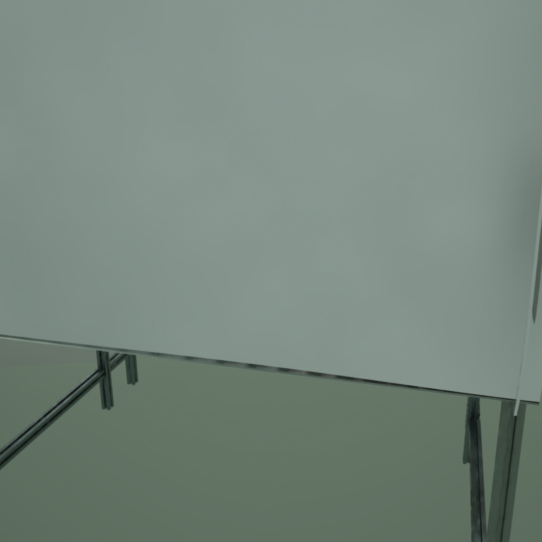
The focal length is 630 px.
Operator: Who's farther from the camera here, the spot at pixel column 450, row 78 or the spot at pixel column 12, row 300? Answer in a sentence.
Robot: The spot at pixel column 12, row 300 is farther.
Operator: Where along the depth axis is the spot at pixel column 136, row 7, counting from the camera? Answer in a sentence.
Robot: It's 822 millimetres away.
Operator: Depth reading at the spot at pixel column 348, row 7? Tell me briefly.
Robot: Roughly 755 millimetres from the viewpoint.
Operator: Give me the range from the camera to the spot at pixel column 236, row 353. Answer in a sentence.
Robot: It's roughly 970 millimetres from the lens.
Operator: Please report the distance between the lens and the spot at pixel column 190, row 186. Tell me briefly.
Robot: Around 889 millimetres.
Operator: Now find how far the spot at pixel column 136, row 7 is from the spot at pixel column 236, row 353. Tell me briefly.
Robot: Approximately 511 millimetres.
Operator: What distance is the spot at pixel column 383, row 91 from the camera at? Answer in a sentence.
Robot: It's 778 millimetres away.
